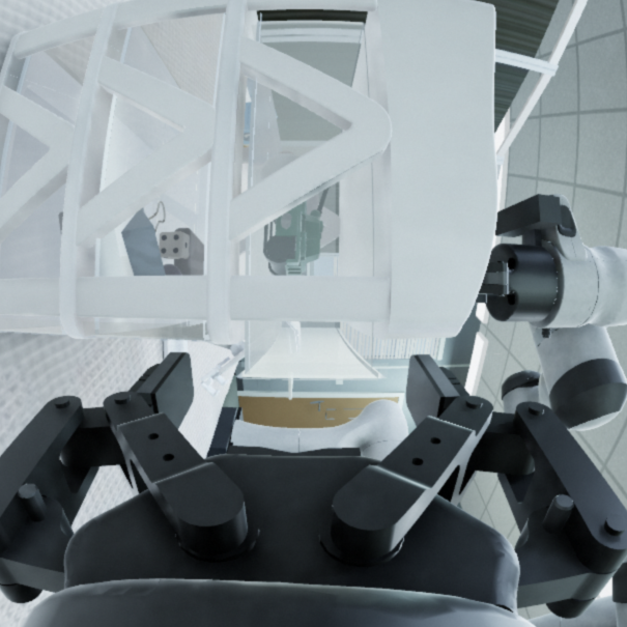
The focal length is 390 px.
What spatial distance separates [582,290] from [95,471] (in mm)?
379

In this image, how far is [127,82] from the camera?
121mm

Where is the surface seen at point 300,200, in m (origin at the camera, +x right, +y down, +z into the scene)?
(-0.005, -0.039, 0.129)

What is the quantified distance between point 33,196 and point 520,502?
0.660 ft

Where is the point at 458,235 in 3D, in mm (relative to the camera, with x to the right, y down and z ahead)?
(51, -27, 126)

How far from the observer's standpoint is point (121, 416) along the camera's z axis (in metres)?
0.09

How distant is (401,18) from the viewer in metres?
0.12

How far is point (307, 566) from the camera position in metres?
0.05

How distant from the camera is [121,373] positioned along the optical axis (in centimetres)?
29.1

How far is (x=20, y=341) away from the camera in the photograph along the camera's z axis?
16.5 centimetres

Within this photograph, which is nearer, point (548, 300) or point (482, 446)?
point (482, 446)

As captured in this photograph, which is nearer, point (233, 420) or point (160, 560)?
point (160, 560)

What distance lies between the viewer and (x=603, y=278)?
298 millimetres

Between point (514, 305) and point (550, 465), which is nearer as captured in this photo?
point (550, 465)

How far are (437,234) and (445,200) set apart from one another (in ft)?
0.04

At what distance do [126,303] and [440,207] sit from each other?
0.12m

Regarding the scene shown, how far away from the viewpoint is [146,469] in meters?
0.07
